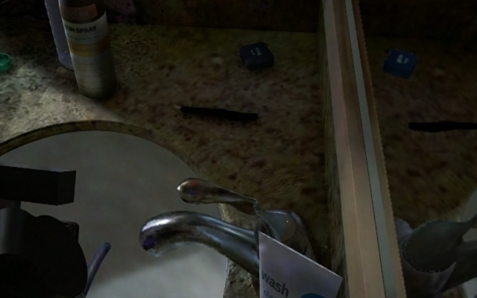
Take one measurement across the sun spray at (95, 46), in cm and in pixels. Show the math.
True span ≈ 5.2 cm
Endpoints: (69, 51), (110, 44)
Apparent span = √((110 − 69)² + (51 − 44)²) = 42 px
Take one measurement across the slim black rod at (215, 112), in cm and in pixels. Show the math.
True span ≈ 10.2 cm
Endpoints: (179, 108), (257, 118)
Apparent span = √((257 − 179)² + (118 − 108)²) = 79 px
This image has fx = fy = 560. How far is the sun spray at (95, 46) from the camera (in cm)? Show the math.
Distance from the camera = focal length × true span ÷ apparent span = 560 × 5.2 ÷ 42 = 69.3 cm
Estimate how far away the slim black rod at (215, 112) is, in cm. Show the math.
Distance from the camera = focal length × true span ÷ apparent span = 560 × 10.2 ÷ 79 = 72.3 cm
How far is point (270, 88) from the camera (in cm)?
77.4
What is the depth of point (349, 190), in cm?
48.2
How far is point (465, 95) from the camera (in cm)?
26.5
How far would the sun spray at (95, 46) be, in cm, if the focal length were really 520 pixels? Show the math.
Distance from the camera = focal length × true span ÷ apparent span = 520 × 5.2 ÷ 42 = 64.4 cm
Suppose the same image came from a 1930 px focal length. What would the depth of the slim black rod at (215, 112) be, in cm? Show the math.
Distance from the camera = focal length × true span ÷ apparent span = 1930 × 10.2 ÷ 79 = 249.2 cm
